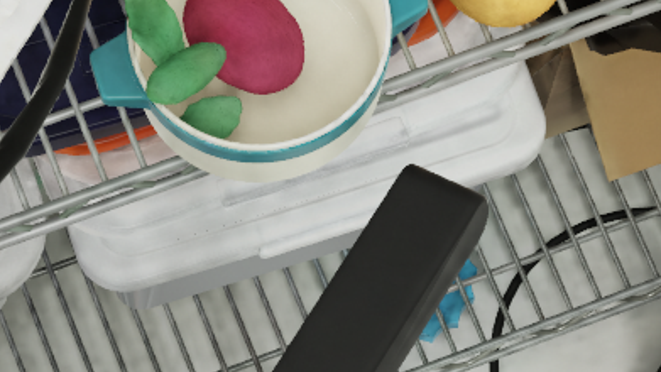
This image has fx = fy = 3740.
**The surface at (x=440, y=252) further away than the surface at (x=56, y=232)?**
No.

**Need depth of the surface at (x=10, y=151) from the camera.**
1.47 m.

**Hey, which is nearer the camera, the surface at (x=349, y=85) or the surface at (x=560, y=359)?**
The surface at (x=349, y=85).

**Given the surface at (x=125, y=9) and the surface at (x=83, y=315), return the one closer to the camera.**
The surface at (x=125, y=9).

